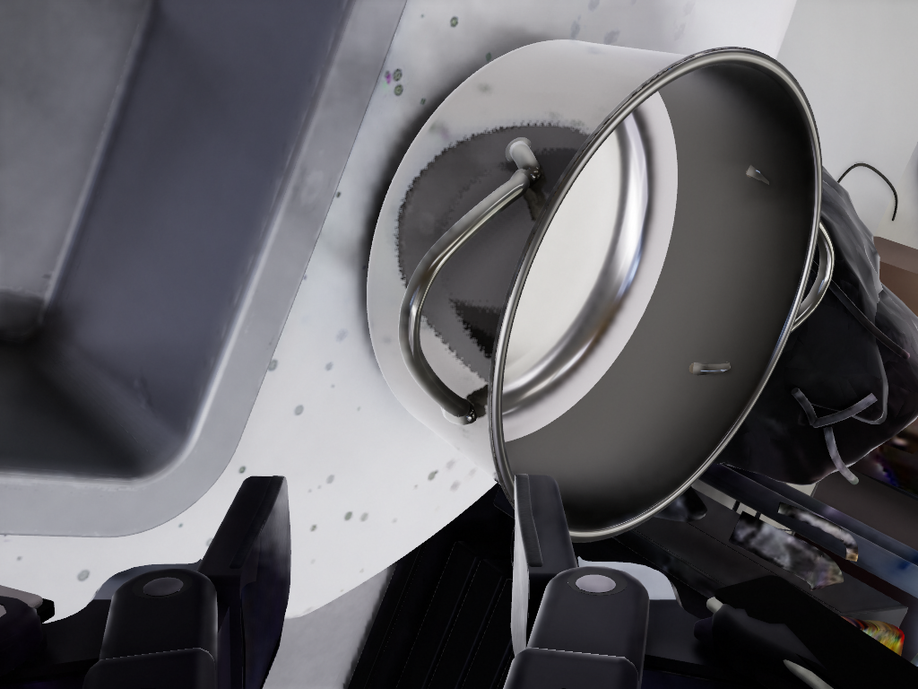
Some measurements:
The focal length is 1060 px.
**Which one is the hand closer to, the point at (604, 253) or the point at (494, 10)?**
The point at (494, 10).

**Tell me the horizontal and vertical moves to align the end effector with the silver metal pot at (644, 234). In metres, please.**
0.069 meters right and 0.024 meters up.

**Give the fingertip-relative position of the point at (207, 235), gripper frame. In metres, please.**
0.053 meters left, 0.035 meters up and 0.102 meters forward.

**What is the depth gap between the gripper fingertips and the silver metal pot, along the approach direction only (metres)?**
0.185 meters.

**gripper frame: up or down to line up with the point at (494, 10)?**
Up.

